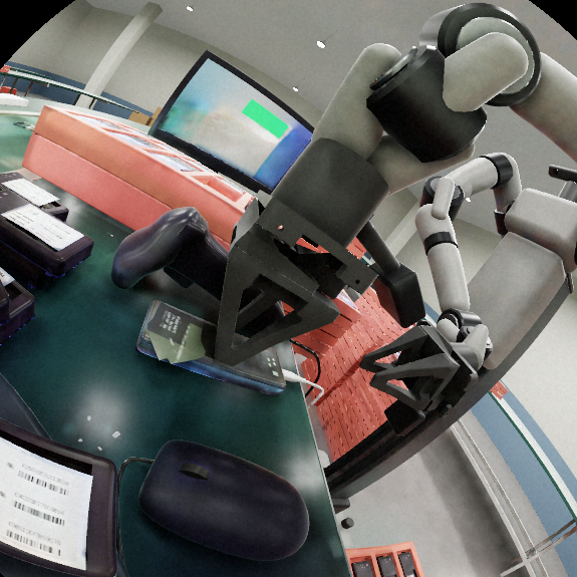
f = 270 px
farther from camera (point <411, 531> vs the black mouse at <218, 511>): Point <411, 531>.
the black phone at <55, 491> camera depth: 5 cm.
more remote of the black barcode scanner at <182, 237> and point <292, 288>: The black barcode scanner at <182, 237>.
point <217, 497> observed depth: 8 cm.
